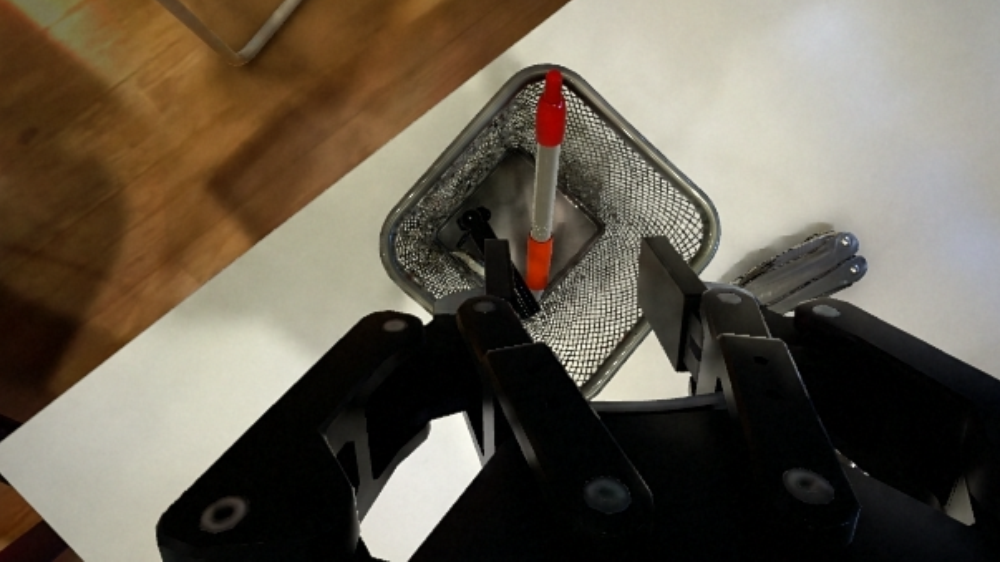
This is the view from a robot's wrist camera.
How far forward must the end effector still travel before its fingertips draw even with the pen near 536,276?
Options: 10.4 centimeters | 6.3 centimeters
10.4 centimeters
The wire mesh basket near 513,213: how far in front of the fingers, along the direction the hand points?
Options: 14.1 centimeters | 65.3 centimeters | 30.3 centimeters | 140.7 centimeters
14.1 centimeters
I need the offset from my fingertips to the surface at 778,287 along my own left/right, up/down and forward/back axes.
Options: 13.4 centimeters to the right, then 7.2 centimeters up, then 11.8 centimeters forward | 13.4 centimeters to the right, then 7.2 centimeters down, then 11.8 centimeters forward | 13.4 centimeters to the left, then 7.2 centimeters up, then 11.8 centimeters forward | 13.4 centimeters to the left, then 7.2 centimeters down, then 11.8 centimeters forward
13.4 centimeters to the right, then 7.2 centimeters down, then 11.8 centimeters forward
Relative to where the hand is now, is the surface at 645,159 left or right?
Options: left | right
right
To get my fingers lined up with the wire mesh basket, which way and how far do I move sideways? Give it in cm.
0.9 centimeters to the left
How much does the wrist need to advance for the fingertips to be even with the surface at 645,159?
Options: 35.8 centimeters | 18.7 centimeters | 9.7 centimeters | 5.1 centimeters
5.1 centimeters
